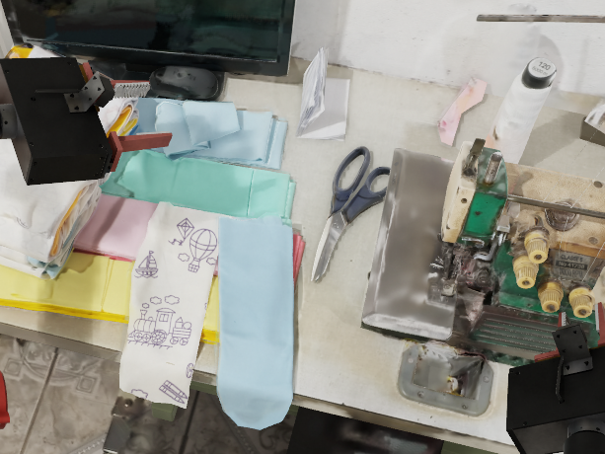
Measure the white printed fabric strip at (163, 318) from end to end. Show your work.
True size ≈ 26.0 cm
Endpoints: (145, 398), (190, 208)
Apparent size = √((190 - 145)² + (398 - 208)²) = 195 px
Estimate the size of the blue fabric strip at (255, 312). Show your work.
True size ≈ 27.6 cm
Endpoints: (254, 428), (256, 218)
Apparent size = √((256 - 254)² + (428 - 218)²) = 210 px
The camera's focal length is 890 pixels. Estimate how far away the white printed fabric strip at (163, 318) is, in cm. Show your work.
Depth = focal length · true size / apparent size = 890 · 26.0 / 195 = 118.7 cm
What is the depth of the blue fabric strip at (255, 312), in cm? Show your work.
Depth = focal length · true size / apparent size = 890 · 27.6 / 210 = 117.0 cm
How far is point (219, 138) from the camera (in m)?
1.265
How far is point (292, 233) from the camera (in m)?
1.192
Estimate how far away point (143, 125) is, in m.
1.275
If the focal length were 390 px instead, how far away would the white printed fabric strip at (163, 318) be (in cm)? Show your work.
Depth = focal length · true size / apparent size = 390 · 26.0 / 195 = 52.0 cm
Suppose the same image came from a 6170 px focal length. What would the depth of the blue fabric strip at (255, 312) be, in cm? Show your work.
Depth = focal length · true size / apparent size = 6170 · 27.6 / 210 = 810.9 cm
